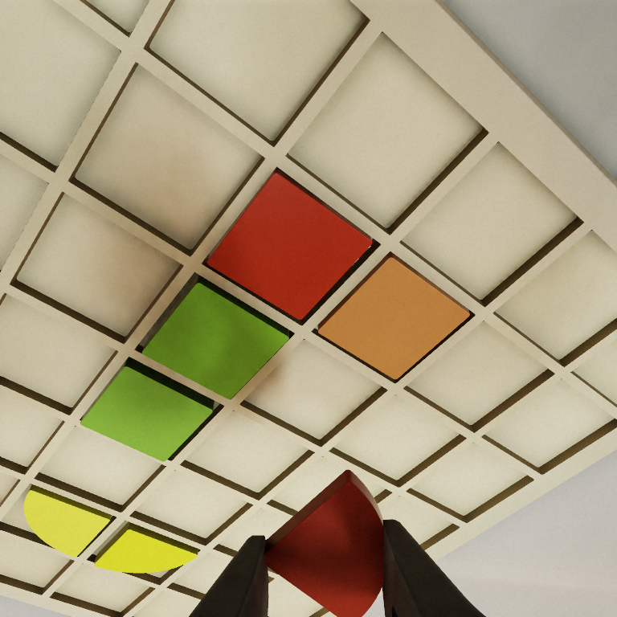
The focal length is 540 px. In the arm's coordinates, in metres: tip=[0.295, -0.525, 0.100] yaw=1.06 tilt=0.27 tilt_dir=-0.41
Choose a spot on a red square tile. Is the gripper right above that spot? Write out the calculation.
Red square tile: at (308, 255)
Going straight down, the gripper lands at: (315, 401)
Error right in the picture ≈ 0.000 m
Error up in the picture ≈ 0.046 m
Picture right, in the arm's axes = (cos(yaw), sin(yaw)) = (cos(1.06), sin(1.06)) = (0.489, 0.872)
Picture up, in the arm's axes = (-sin(yaw), cos(yaw)) = (-0.872, 0.489)
Move = error right × picture right + error up × picture up = 0.000 × (0.489, 0.872) + 0.046 × (-0.872, 0.489) = (-0.040, 0.022) m
Target = tip + move = (0.295, -0.525) + (-0.040, 0.022) = (0.255, -0.503) m
Distance to move = √((-0.040)² + 0.022²) = 0.046 m
Lined up (within 0.02 m)? 0.046 ≥ 0.02, so no
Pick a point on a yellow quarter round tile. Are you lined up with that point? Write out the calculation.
Yellow quarter round tile: at (59, 515)
Going straight down, the gripper lands at: (315, 401)
Error right in the picture ≈ -0.077 m
Error up in the picture ≈ -0.039 m
Picture right, in the arm's axes = (cos(yaw), sin(yaw)) = (cos(1.06), sin(1.06)) = (0.489, 0.872)
Picture up, in the arm's axes = (-sin(yaw), cos(yaw)) = (-0.872, 0.489)
Move = error right × picture right + error up × picture up = -0.077 × (0.489, 0.872) + (-0.039) × (-0.872, 0.489) = (-0.004, -0.086) m
Target = tip + move = (0.295, -0.525) + (-0.004, -0.086) = (0.291, -0.611) m
Distance to move = √((-0.004)² + (-0.086)²) = 0.086 m
Lined up (within 0.02 m)? 0.086 ≥ 0.02, so no
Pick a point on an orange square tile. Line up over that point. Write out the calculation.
Orange square tile: at (408, 304)
Going straight down, the gripper lands at: (315, 401)
Error right in the picture ≈ 0.021 m
Error up in the picture ≈ 0.031 m
Picture right, in the arm's axes = (cos(yaw), sin(yaw)) = (cos(1.06), sin(1.06)) = (0.489, 0.872)
Picture up, in the arm's axes = (-sin(yaw), cos(yaw)) = (-0.872, 0.489)
Move = error right × picture right + error up × picture up = 0.021 × (0.489, 0.872) + 0.031 × (-0.872, 0.489) = (-0.017, 0.033) m
Target = tip + move = (0.295, -0.525) + (-0.017, 0.033) = (0.278, -0.492) m
Distance to move = √((-0.017)² + 0.033²) = 0.037 m
Lined up before moving (within 0.02 m)? 0.037 ≥ 0.02, so no
